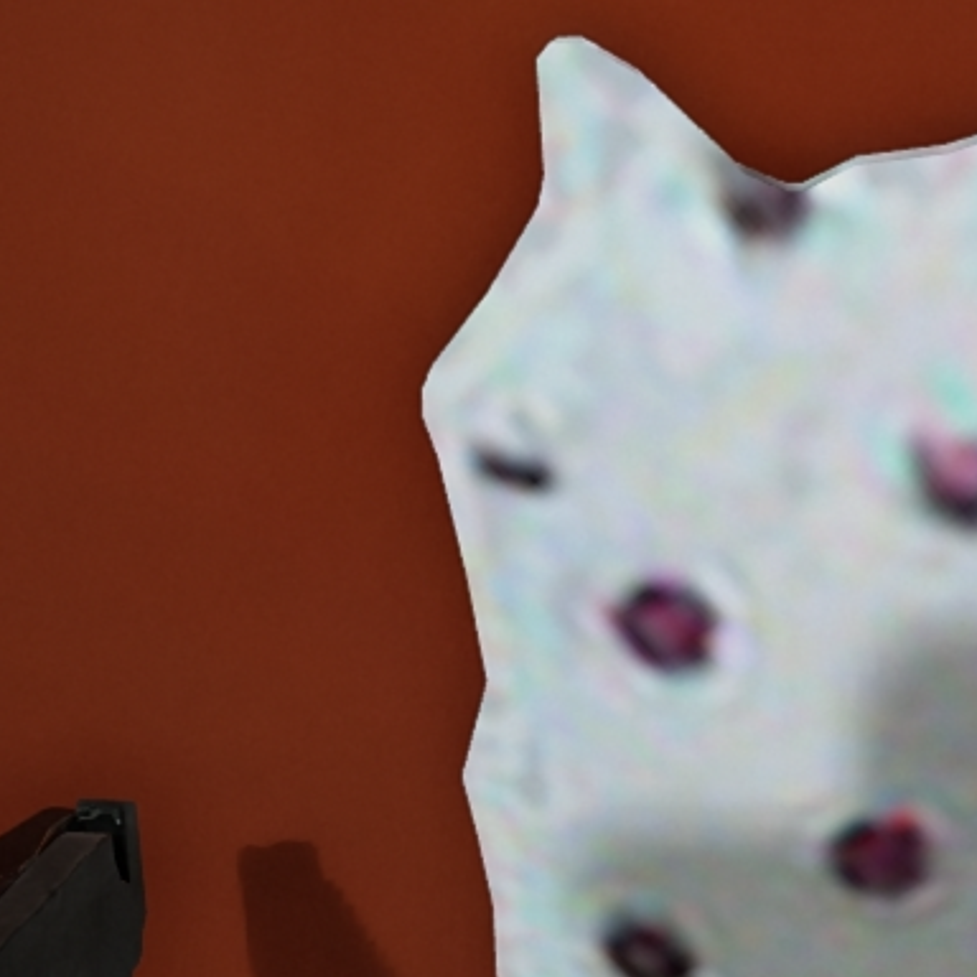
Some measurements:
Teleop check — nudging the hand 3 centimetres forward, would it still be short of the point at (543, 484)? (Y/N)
N
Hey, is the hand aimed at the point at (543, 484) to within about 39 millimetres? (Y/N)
Y
